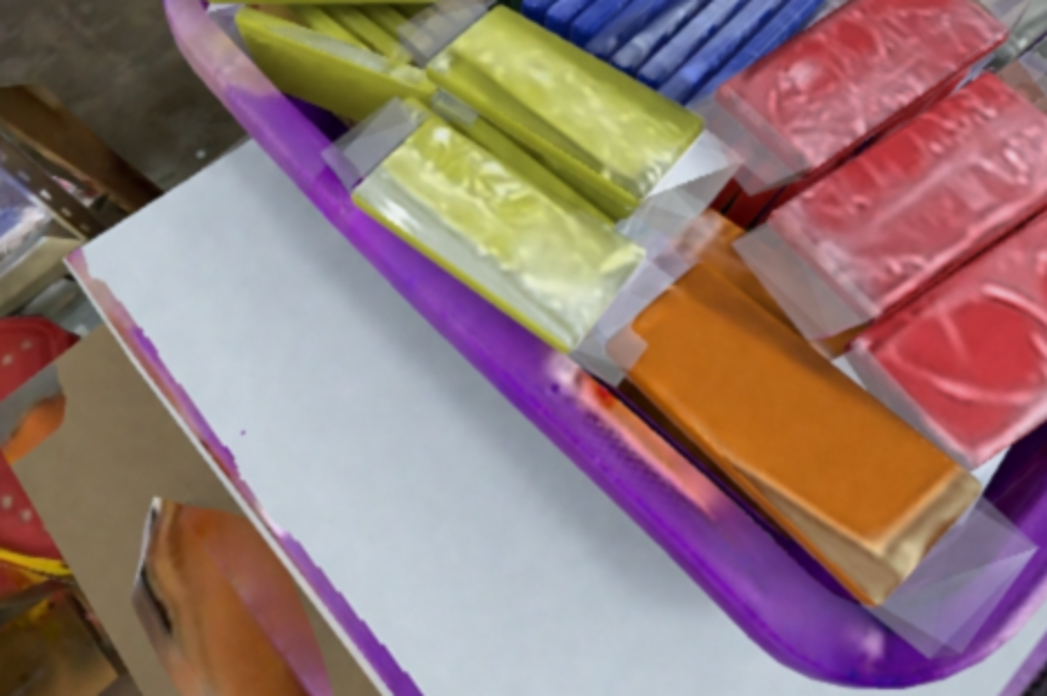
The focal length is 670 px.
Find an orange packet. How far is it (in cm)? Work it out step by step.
Pixel: (715, 355)
Endpoints: (756, 502), (853, 381)
Span in pixels = √((853 - 756)² + (502 - 381)²) = 155 px
Physical span ≈ 3.3 cm
Distance = focal length · physical span / span in pixels = 670 · 3.3 / 155 = 14.3 cm
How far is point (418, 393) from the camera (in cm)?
22.0
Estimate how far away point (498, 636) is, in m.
0.19
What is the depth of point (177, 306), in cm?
23.9
